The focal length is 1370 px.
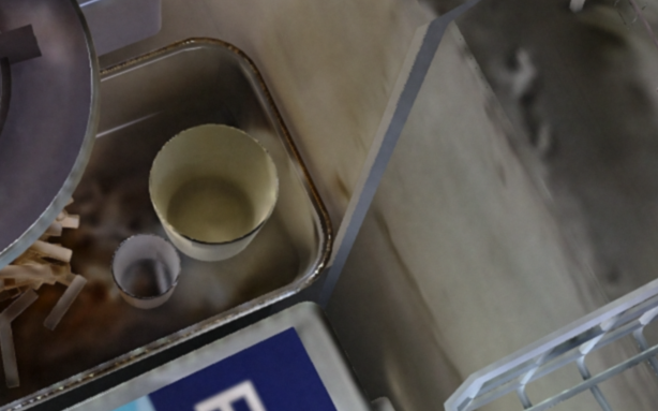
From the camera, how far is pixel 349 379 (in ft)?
2.637

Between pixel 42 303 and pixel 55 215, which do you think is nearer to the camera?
pixel 55 215

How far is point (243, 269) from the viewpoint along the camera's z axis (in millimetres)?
918

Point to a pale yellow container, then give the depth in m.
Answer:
[203, 170], 0.918 m

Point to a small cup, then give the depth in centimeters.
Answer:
(140, 259), 90.8 centimeters

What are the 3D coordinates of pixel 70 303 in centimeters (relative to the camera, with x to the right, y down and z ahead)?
(-16.2, 6.1, 86.6)

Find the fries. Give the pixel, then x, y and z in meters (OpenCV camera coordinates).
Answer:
(38, 273), at (-0.181, 0.042, 0.861)

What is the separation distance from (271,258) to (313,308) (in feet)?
0.372

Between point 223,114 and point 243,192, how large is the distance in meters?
0.062

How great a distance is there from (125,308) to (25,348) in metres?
0.068

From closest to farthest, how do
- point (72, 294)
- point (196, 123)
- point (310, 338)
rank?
point (310, 338) → point (72, 294) → point (196, 123)

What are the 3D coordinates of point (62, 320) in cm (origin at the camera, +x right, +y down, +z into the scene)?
(-17.2, 7.4, 89.3)

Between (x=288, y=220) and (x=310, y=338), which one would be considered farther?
(x=288, y=220)

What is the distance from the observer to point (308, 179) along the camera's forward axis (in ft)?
2.876

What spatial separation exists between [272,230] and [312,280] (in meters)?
0.085

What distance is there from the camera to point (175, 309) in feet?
2.965

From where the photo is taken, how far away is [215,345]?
0.803 meters

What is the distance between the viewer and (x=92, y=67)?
0.702m

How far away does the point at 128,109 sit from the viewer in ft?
3.046

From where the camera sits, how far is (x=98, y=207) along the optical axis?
3.020 feet
